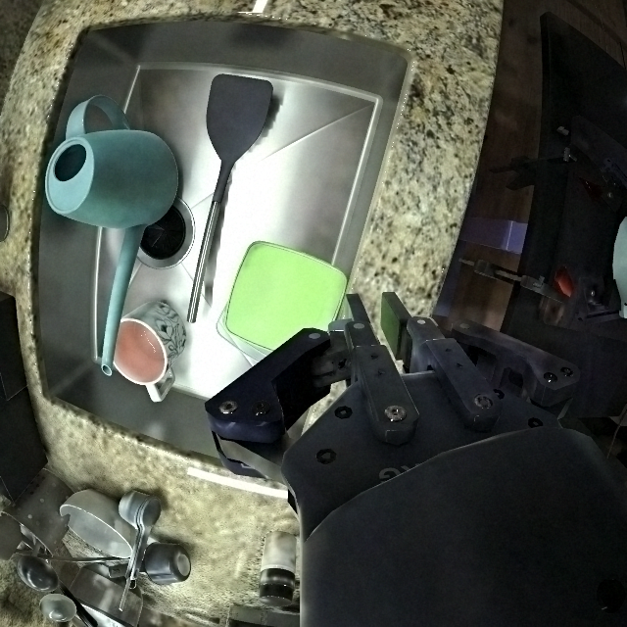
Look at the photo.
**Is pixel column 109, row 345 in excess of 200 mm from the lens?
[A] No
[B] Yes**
B

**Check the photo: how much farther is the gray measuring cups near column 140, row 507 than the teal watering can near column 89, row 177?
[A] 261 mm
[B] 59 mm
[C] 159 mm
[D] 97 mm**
D

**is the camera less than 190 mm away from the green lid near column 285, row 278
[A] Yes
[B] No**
B

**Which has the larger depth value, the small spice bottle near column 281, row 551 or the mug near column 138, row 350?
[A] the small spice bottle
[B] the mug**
B

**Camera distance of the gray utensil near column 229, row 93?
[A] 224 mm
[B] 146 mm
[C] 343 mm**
C

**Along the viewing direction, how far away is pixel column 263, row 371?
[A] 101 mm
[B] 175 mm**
A

